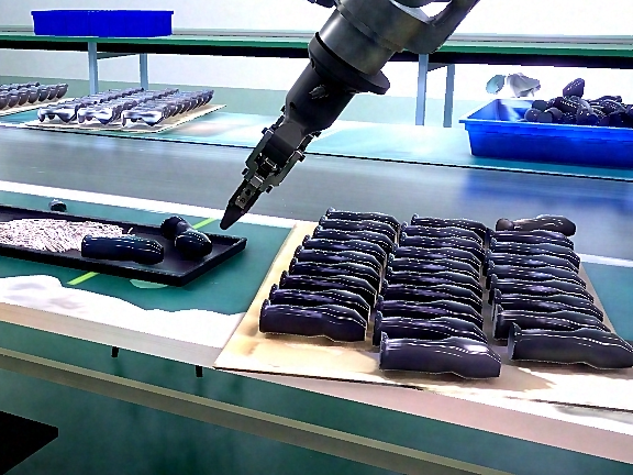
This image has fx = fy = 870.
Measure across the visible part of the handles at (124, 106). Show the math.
Real size ≈ 37.1 cm
Edge pixels: (47, 106), (201, 106)
Apparent size = 201 − 47 = 154 px
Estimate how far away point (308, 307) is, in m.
0.73
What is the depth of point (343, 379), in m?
0.66
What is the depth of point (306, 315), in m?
0.72
